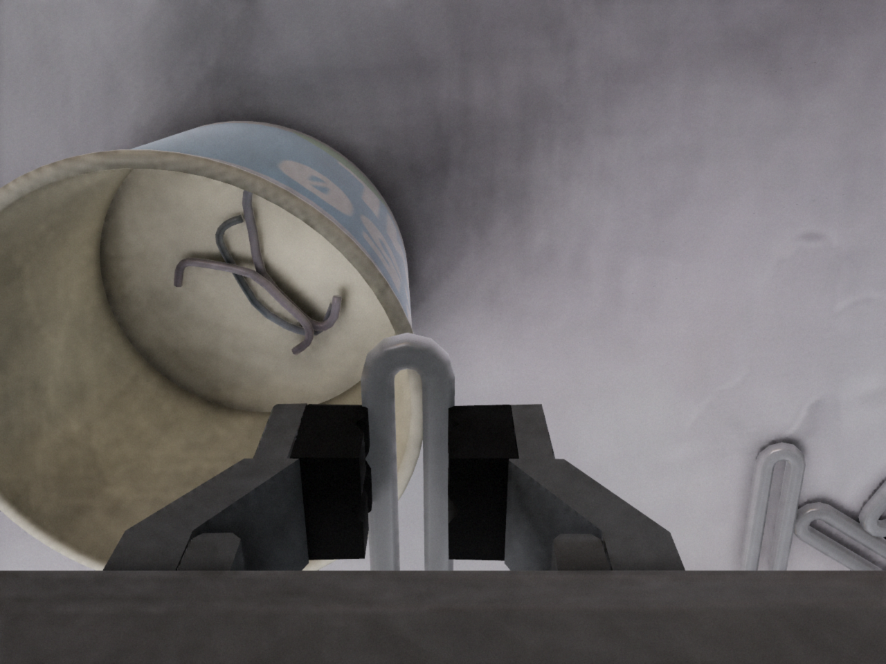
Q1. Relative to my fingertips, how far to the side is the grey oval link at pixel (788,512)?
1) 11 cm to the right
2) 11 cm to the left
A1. 1

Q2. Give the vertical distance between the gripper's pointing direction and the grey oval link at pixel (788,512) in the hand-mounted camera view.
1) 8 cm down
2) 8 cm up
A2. 1

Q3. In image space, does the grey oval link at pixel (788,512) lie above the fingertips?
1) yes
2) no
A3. 2

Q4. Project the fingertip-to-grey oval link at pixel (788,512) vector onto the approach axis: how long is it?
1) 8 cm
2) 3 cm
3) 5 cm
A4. 1

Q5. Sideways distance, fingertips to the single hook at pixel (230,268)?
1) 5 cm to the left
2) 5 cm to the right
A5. 1

